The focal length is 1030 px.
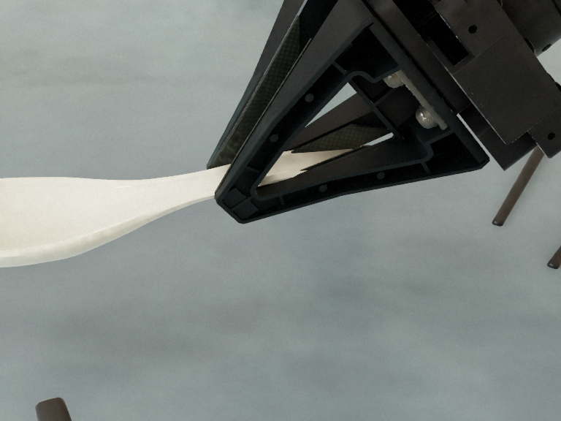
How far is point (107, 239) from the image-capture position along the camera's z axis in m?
0.321

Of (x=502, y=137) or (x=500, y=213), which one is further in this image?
(x=500, y=213)

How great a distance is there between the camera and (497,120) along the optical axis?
284mm

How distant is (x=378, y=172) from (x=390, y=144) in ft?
0.034

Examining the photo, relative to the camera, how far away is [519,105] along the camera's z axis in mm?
283

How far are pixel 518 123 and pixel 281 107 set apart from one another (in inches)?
2.74

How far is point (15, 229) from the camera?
334 millimetres

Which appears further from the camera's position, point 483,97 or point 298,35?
point 298,35

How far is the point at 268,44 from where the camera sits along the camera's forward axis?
0.331 meters

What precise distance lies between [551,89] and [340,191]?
0.078 m

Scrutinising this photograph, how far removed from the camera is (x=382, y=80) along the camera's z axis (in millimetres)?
314

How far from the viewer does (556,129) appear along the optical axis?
29.0 cm

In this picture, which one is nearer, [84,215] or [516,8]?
[516,8]

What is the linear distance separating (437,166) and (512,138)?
0.130ft

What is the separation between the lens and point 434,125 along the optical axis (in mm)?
309

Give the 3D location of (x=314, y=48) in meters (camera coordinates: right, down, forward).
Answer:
(0.010, -0.047, 0.301)

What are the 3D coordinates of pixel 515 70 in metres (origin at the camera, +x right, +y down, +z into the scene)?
(0.063, -0.038, 0.276)
